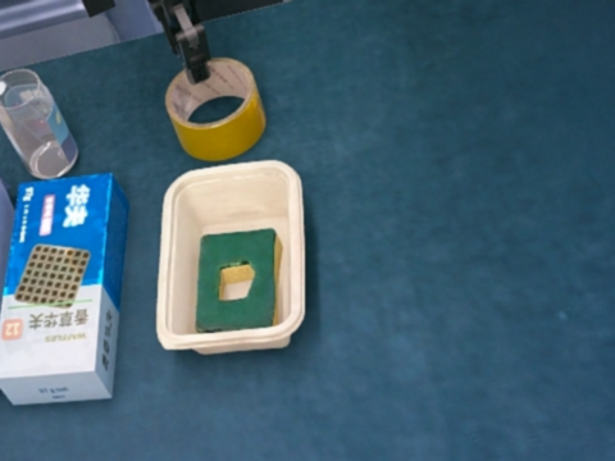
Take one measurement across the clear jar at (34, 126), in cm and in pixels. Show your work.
Actual span ≈ 11.6 cm
Edge pixels: (7, 73), (60, 175)
Apparent span = √((60 - 7)² + (175 - 73)²) = 115 px
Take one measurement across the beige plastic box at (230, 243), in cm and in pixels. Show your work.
Actual span ≈ 17.5 cm
Edge pixels: (230, 163), (230, 352)
Apparent span = 352 - 163 = 189 px
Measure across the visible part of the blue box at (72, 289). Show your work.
Actual span ≈ 10.7 cm
Edge pixels: (5, 283), (121, 294)
Apparent span = √((121 - 5)² + (294 - 283)²) = 117 px
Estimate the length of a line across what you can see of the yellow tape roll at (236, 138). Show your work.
Actual span ≈ 8.7 cm
Edge pixels: (174, 126), (258, 93)
Apparent span = √((258 - 174)² + (126 - 93)²) = 90 px
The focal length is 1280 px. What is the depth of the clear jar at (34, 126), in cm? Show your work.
Distance = focal length · actual span / apparent span = 1280 · 11.6 / 115 = 129.1 cm
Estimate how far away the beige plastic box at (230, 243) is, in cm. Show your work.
Distance = focal length · actual span / apparent span = 1280 · 17.5 / 189 = 118.5 cm
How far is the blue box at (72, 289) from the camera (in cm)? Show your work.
Distance = focal length · actual span / apparent span = 1280 · 10.7 / 117 = 117.1 cm
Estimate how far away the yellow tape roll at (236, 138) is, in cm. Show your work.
Distance = focal length · actual span / apparent span = 1280 · 8.7 / 90 = 123.7 cm
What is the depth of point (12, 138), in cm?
123.9
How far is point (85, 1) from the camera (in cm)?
109.4
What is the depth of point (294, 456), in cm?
105.0
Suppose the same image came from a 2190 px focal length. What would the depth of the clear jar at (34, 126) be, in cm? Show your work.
Distance = focal length · actual span / apparent span = 2190 · 11.6 / 115 = 220.9 cm
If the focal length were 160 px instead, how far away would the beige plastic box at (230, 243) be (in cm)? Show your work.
Distance = focal length · actual span / apparent span = 160 · 17.5 / 189 = 14.8 cm
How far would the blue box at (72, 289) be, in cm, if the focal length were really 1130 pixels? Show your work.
Distance = focal length · actual span / apparent span = 1130 · 10.7 / 117 = 103.3 cm
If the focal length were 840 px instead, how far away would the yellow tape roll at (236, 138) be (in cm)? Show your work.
Distance = focal length · actual span / apparent span = 840 · 8.7 / 90 = 81.2 cm
